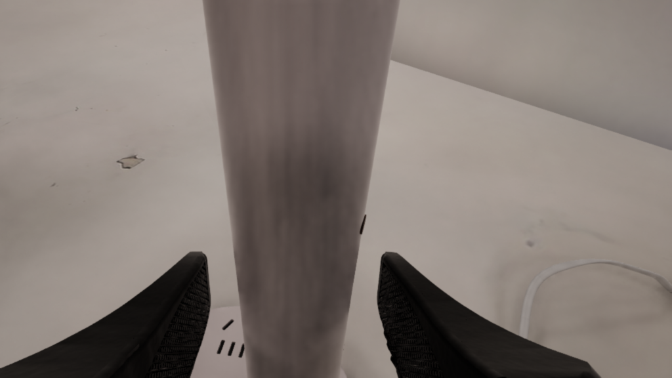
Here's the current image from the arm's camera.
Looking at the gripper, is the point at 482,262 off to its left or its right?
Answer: Right.
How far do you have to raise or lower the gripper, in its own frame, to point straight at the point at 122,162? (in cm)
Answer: Down by 4.4 cm.
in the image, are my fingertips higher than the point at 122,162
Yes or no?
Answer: No.
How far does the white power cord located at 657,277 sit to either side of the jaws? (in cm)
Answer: Right by 27.6 cm.
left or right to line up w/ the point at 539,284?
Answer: Right.
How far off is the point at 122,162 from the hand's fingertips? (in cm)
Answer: 33.8 cm.
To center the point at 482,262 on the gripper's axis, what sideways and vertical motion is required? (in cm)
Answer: Right by 15.8 cm / down by 10.6 cm.
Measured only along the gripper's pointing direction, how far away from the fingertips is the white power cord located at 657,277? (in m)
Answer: 0.108 m.
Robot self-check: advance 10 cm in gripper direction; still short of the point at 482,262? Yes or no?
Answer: Yes.
